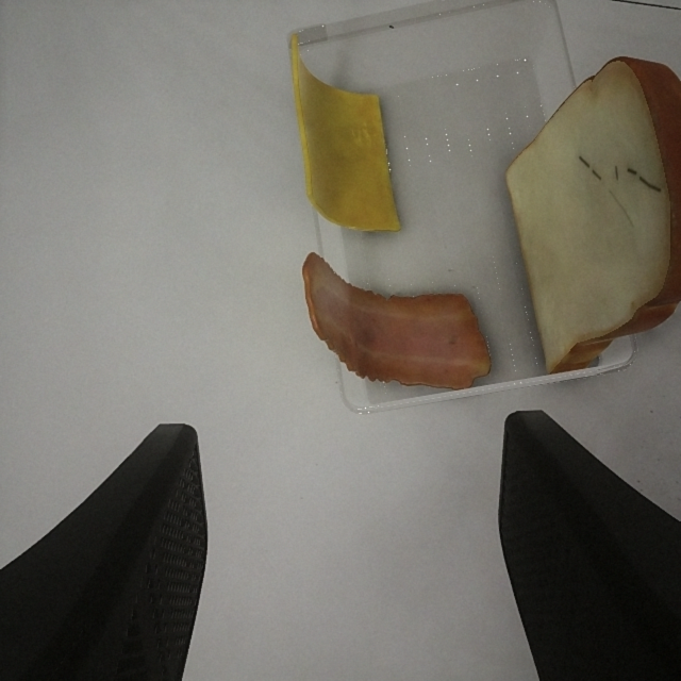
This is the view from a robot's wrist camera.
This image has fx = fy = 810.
1. depth check: point 92,677 vs point 434,452, which is farther
Point 434,452.
2. How far away does point 317,365 sit from the point where this was shot? Roughly is fine. Spell it out.
Seventeen inches.
3. For my depth test, please say which of point 212,644 and point 228,4 is the farther object.
Point 228,4.
